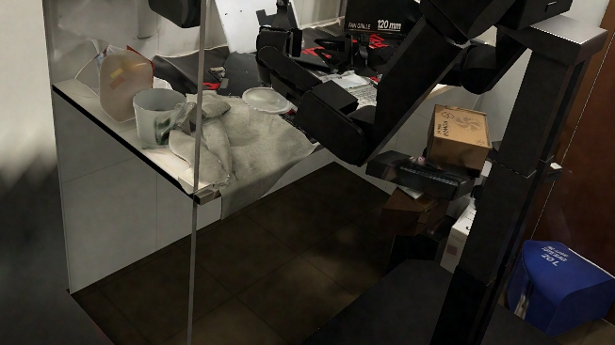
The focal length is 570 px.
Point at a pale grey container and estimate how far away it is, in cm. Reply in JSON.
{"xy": [149, 132], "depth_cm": 125.5}
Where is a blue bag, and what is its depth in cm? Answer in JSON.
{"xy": [543, 275], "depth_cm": 184.0}
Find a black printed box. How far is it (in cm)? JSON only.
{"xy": [371, 13], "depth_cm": 207.8}
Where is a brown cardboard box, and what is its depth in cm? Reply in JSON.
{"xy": [459, 142], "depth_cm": 180.4}
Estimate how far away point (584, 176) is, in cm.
194.7
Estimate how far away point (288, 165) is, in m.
1.306
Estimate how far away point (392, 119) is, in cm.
105.6
